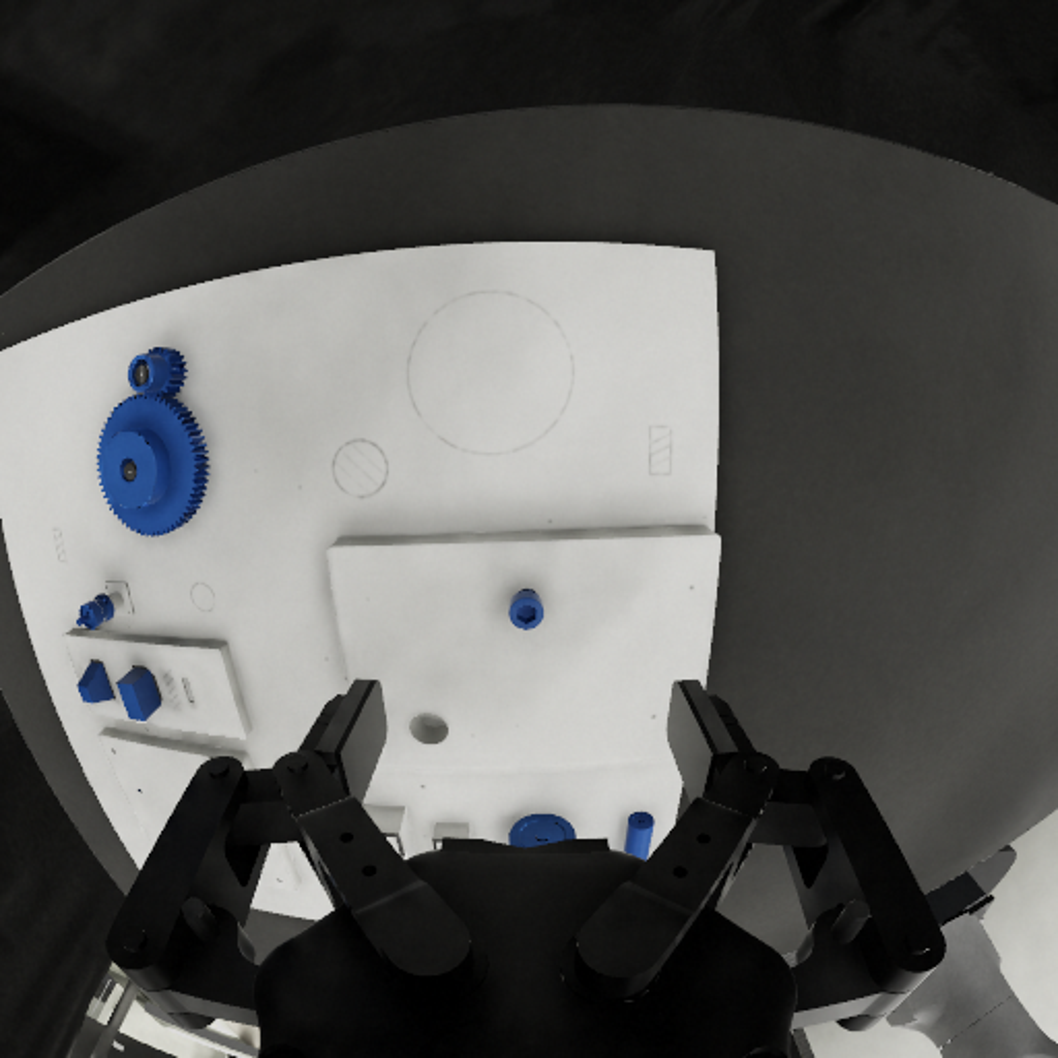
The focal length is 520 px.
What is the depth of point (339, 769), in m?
0.107
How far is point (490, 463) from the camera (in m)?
0.193
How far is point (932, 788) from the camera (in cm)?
26.5
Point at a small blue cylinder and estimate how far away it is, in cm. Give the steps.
Position in the image: (519, 604)
Edge pixels: (525, 589), (525, 630)
Span in pixels = 630 - 589 = 41 px
Real span: about 1.4 cm
Distance = focal length * real span / span in pixels = 520 * 1.4 / 41 = 17.8 cm
